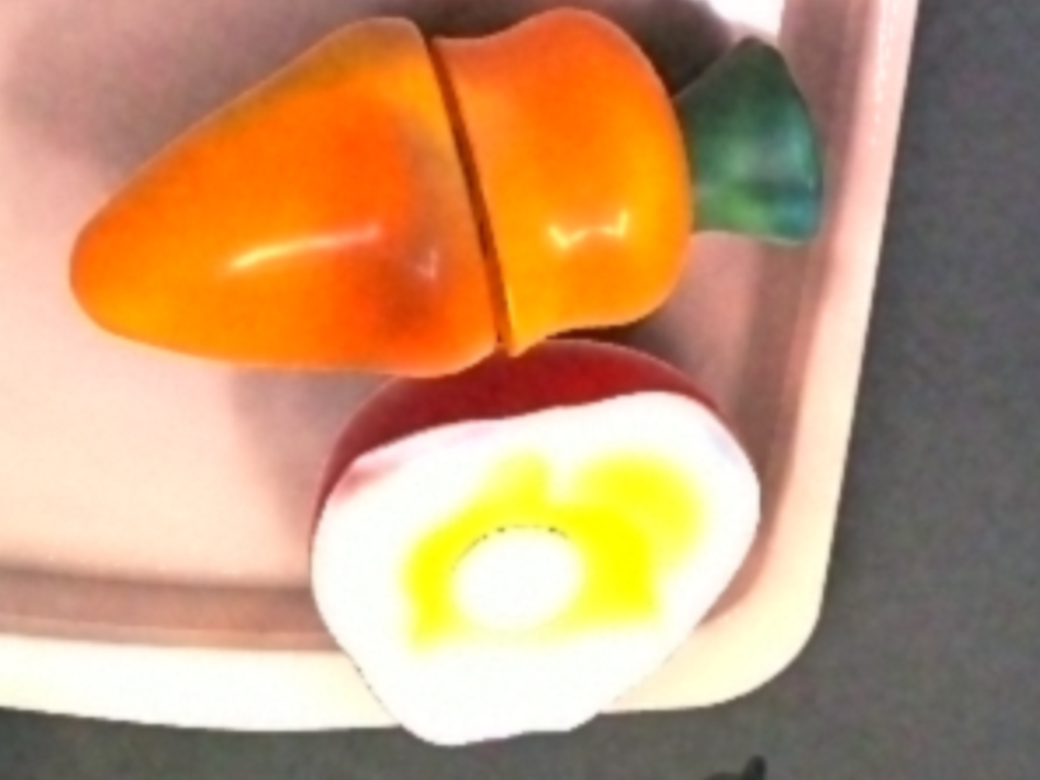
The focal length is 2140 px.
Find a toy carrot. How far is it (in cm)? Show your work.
Location: (590, 232)
Edges: (603, 18), (670, 289)
Apparent size = √((670 - 603)² + (289 - 18)²) = 279 px
Physical size ≈ 2.9 cm
Distance from the camera = focal length · physical size / apparent size = 2140 · 2.9 / 279 = 22.2 cm
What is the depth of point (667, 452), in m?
0.245
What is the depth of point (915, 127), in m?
0.251
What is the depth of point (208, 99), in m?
0.248
